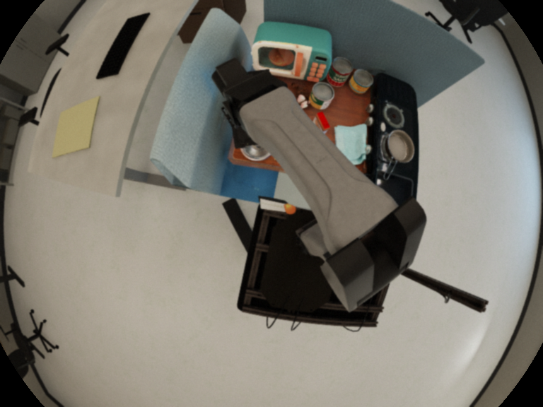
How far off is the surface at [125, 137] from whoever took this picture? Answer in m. 0.538
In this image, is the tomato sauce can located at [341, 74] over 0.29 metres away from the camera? Yes
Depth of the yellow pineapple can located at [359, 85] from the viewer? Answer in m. 0.543
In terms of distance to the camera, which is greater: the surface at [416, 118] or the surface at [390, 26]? surface at [416, 118]
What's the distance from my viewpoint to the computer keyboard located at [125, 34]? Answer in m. 0.526
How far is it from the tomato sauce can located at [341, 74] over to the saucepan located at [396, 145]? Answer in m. 0.265
